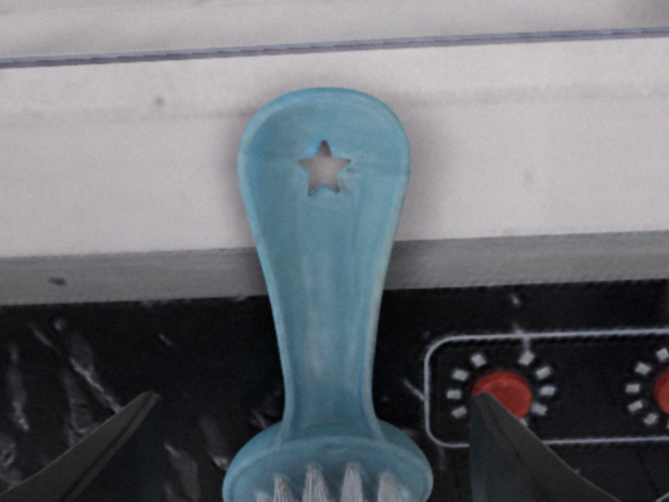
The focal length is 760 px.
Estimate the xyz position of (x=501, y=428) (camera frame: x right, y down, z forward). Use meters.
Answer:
(0.021, 0.022, 0.095)

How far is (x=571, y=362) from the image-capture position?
5.92 inches

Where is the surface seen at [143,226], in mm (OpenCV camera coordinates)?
(-35, -5, 141)

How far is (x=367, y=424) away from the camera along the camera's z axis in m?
0.14

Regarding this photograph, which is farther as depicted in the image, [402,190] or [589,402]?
[589,402]

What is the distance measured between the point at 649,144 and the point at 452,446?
74 millimetres

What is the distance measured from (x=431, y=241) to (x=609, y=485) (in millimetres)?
74

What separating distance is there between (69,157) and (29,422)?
0.06 meters

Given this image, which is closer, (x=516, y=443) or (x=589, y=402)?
(x=516, y=443)

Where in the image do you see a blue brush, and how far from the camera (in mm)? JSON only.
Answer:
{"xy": [308, 457], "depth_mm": 137}

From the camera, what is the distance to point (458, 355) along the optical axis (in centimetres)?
15.0

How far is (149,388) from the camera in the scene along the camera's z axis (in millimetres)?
155

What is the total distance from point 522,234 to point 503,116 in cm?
2.4

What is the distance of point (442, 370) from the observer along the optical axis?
5.98 inches

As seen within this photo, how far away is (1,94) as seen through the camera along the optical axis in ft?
0.42

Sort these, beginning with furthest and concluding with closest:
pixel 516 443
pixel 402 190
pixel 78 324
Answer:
pixel 78 324 → pixel 402 190 → pixel 516 443

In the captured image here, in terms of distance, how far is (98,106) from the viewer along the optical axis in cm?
12.9

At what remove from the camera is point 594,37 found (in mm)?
90
